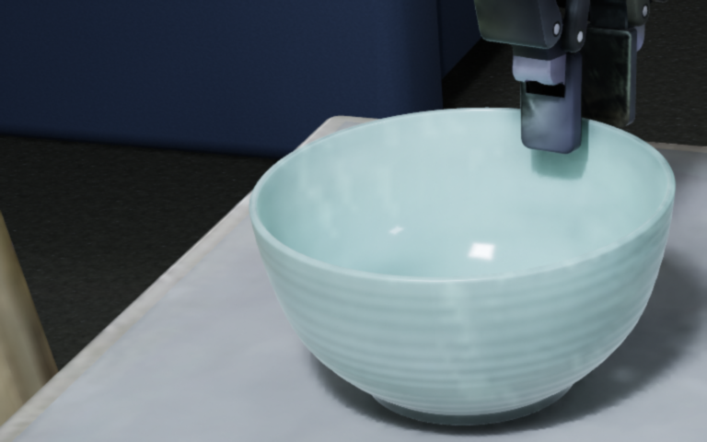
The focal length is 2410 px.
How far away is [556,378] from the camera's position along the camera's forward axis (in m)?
0.817

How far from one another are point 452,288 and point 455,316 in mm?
11

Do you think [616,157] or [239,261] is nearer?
[616,157]

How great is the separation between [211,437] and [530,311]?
0.133 metres

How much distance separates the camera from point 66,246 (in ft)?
9.368

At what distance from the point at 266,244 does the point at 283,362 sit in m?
0.090

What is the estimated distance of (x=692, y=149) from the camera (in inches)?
41.51

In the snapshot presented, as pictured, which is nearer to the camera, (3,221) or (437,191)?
(437,191)

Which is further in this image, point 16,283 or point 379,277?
point 16,283

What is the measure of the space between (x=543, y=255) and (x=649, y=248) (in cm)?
10.1

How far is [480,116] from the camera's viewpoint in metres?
0.912

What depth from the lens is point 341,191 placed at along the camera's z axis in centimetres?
90.4

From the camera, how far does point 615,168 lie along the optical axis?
2.908 feet

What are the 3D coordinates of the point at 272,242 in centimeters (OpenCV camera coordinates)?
(-2.8, 0.7, 81.6)

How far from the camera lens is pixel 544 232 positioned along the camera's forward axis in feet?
2.988

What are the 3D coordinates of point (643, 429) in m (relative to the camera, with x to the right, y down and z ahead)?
(0.100, 0.072, 0.833)

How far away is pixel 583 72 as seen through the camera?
923mm

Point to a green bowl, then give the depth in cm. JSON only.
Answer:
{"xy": [380, 233], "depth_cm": 91.3}
